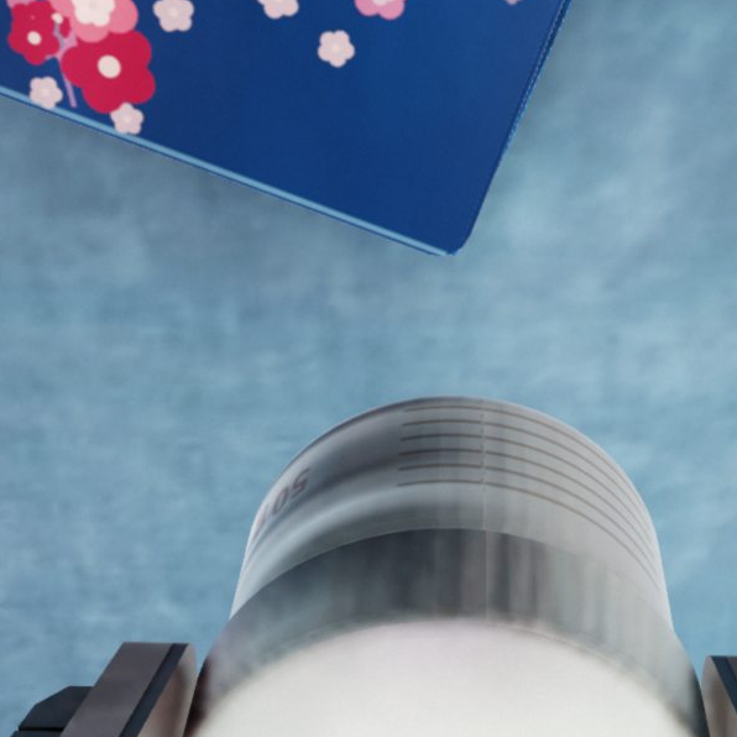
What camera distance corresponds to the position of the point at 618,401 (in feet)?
0.873

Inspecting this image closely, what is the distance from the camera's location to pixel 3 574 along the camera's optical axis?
292 mm

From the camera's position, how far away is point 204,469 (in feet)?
0.912

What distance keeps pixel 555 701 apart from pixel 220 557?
16.2 centimetres

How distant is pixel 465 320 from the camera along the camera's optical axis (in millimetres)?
261

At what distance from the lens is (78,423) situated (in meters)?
0.275

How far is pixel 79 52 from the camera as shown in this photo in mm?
203

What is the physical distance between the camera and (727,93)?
23.9cm

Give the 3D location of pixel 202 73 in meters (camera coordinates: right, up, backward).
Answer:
(-0.022, 0.039, -0.203)

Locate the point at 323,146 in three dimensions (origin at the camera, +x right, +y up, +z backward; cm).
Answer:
(-0.6, 3.0, -20.6)

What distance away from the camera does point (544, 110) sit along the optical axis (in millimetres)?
243

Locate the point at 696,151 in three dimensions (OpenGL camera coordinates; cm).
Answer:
(5.5, 3.6, -24.4)

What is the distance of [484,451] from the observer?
0.518 feet
